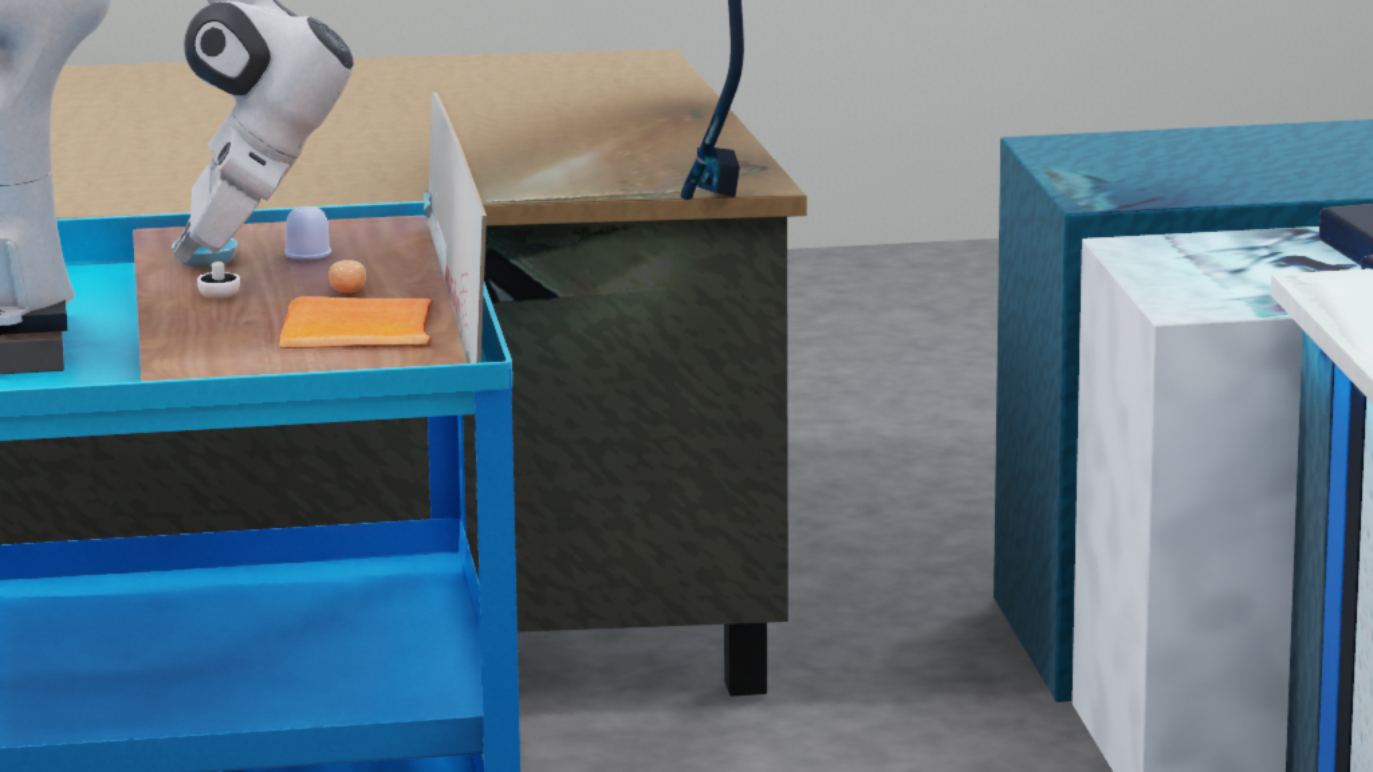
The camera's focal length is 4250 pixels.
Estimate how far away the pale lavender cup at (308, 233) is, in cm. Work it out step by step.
True span: about 6.0 cm
Opposite edges: (308, 206), (308, 259)
Span in the image = 259 - 206 = 53 px
Distance = focal length * true span / span in the image = 4250 * 6.0 / 53 = 481.1 cm
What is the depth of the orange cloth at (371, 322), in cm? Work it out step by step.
True span: about 14.7 cm
Opposite edges: (284, 322), (425, 322)
Span in the image = 425 - 284 = 141 px
Distance = focal length * true span / span in the image = 4250 * 14.7 / 141 = 443.1 cm
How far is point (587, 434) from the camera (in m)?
5.407
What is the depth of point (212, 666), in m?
4.690
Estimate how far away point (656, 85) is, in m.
5.836
